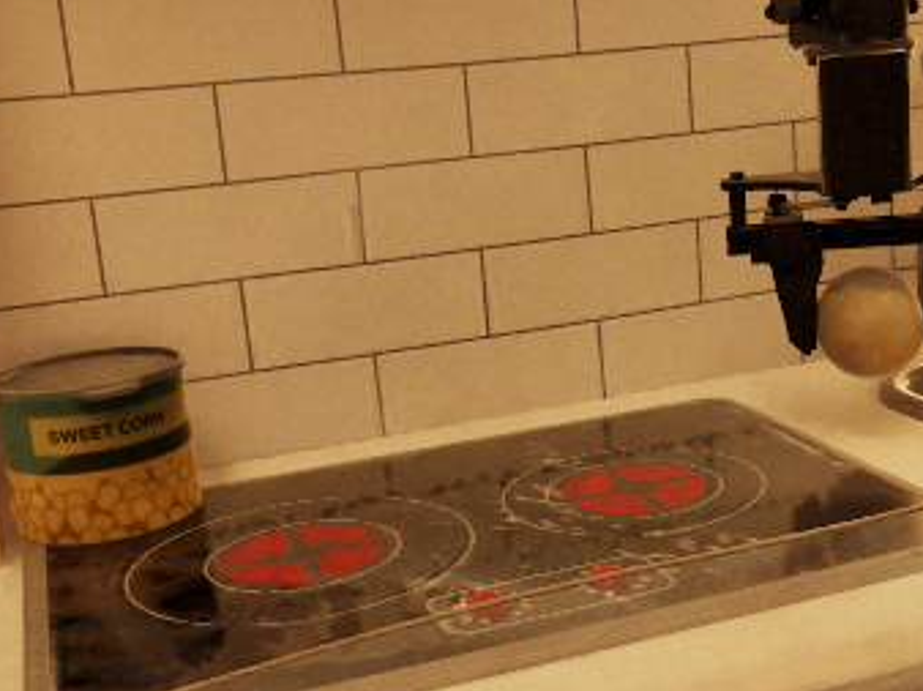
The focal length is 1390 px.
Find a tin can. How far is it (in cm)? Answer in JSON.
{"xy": [64, 438], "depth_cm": 45.4}
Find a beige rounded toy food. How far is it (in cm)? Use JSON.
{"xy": [853, 331], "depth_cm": 49.2}
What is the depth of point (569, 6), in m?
0.57
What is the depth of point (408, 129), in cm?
55.3
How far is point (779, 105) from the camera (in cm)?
61.1
